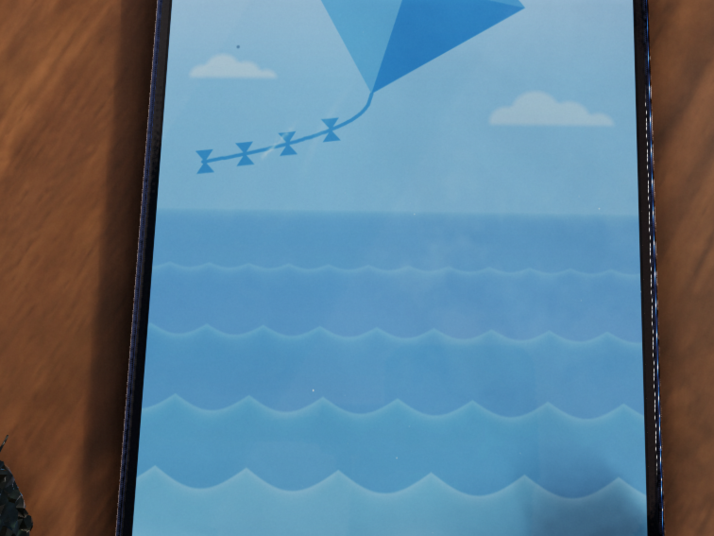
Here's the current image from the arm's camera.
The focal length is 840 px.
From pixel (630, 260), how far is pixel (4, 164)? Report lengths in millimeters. 98 millimetres
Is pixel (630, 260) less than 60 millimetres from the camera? No
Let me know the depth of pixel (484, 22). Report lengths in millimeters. 126 millimetres
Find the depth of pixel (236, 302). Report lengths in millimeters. 122 millimetres
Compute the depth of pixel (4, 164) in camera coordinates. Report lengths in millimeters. 136 millimetres
